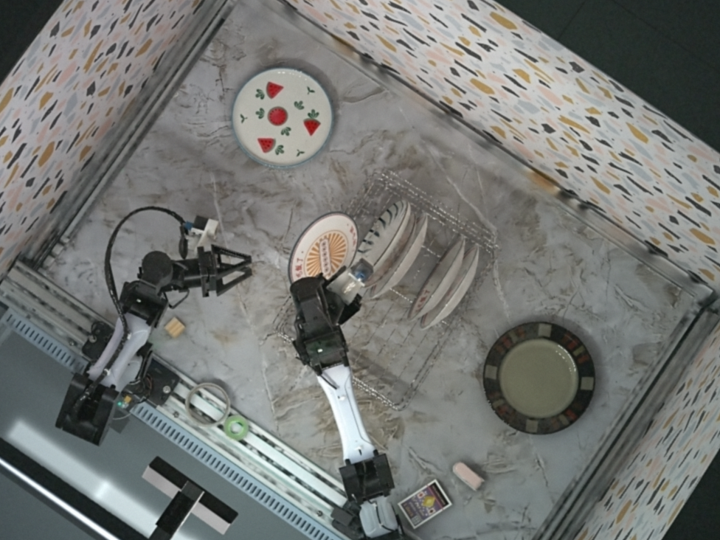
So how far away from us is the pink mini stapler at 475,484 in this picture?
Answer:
4.61 metres.
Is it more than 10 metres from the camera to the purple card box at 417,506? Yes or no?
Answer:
No.
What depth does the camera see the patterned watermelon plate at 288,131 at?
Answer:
4.73 metres.
